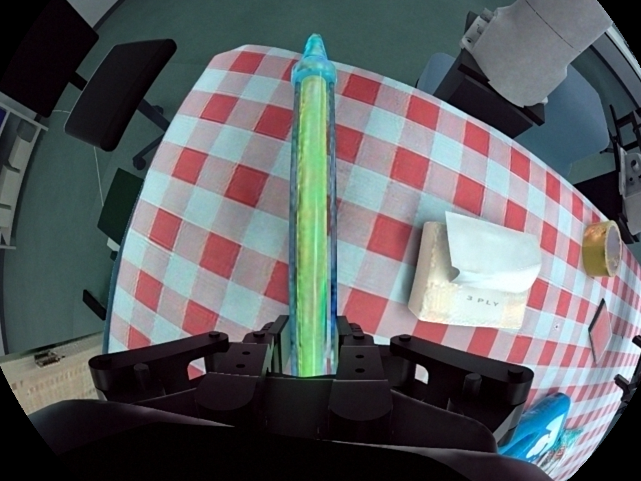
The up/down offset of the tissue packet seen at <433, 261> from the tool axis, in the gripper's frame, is 3.8 cm up.
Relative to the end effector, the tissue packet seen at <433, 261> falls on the right.
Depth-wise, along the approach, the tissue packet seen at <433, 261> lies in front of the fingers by 6.7 cm.
